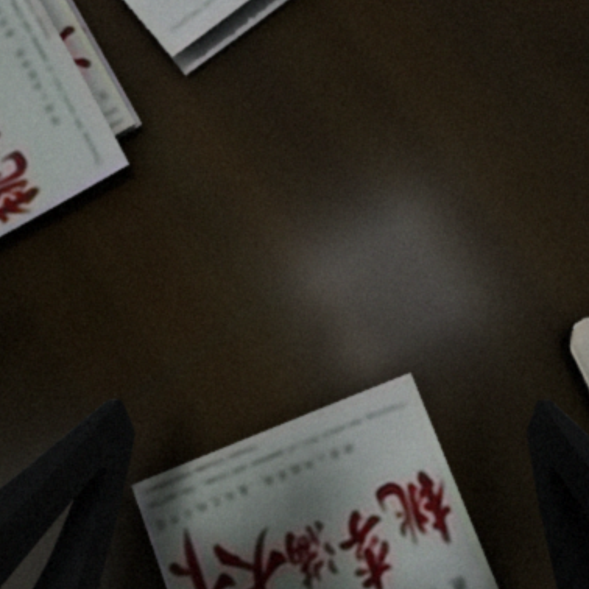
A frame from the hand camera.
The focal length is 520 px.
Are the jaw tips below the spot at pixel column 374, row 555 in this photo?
No.

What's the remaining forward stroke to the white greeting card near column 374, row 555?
0.2in.

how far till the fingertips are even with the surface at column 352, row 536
About 0.4in.

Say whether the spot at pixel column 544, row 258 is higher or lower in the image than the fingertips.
In the image, the spot at pixel column 544, row 258 appears higher than the fingertips.

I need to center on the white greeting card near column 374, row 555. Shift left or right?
Right!

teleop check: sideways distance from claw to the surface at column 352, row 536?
Looks like 0.2in to the right.

